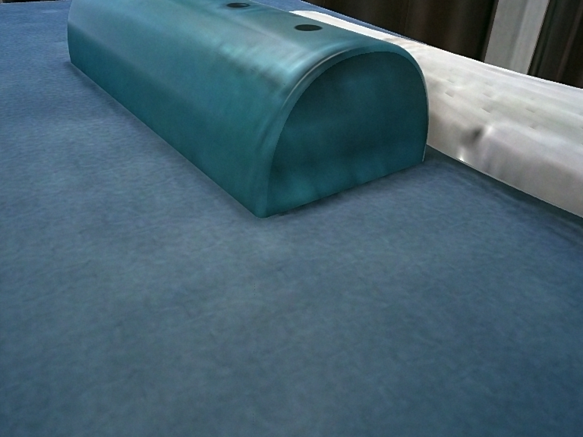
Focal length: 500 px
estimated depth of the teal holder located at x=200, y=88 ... 5.7 in
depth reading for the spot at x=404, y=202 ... 5.6 in
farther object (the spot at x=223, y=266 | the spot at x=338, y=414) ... the spot at x=223, y=266
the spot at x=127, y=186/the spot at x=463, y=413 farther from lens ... the spot at x=127, y=186
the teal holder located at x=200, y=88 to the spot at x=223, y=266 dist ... 2.3 in
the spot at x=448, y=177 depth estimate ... 6.1 in
